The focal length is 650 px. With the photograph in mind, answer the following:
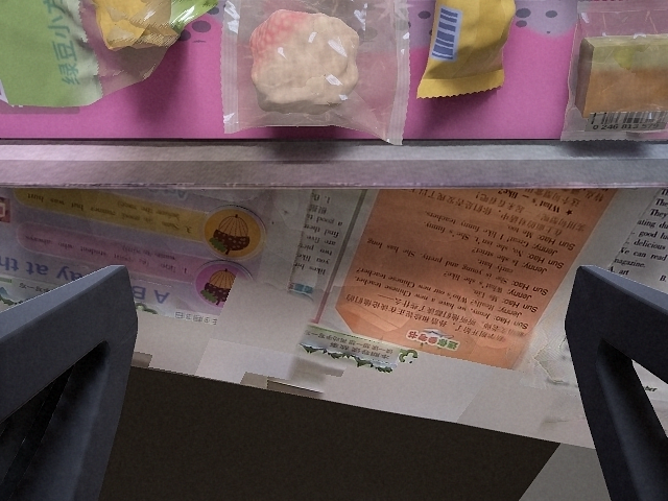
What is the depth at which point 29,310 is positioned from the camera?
0.284ft

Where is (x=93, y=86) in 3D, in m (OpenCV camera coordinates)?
(-0.091, -0.062, 0.245)

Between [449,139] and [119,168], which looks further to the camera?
[449,139]

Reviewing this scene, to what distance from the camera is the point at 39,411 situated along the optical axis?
585 millimetres

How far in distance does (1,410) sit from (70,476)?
0.026 m

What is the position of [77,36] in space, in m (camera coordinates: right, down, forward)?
(-0.092, -0.077, 0.233)

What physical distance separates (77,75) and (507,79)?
162 millimetres

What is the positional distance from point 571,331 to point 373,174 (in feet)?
0.437

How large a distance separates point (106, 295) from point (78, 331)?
12 millimetres

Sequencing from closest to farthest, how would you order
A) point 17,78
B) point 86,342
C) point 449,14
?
point 86,342 < point 449,14 < point 17,78

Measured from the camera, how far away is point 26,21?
234 millimetres

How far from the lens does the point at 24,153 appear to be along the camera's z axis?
0.848 feet

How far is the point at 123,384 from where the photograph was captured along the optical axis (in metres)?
0.114

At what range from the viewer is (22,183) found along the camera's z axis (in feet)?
0.777

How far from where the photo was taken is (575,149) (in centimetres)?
26.0

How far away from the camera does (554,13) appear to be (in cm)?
23.6

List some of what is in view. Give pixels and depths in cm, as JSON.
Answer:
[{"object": "yellow stick packet", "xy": [473, 54], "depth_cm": 22.5}]
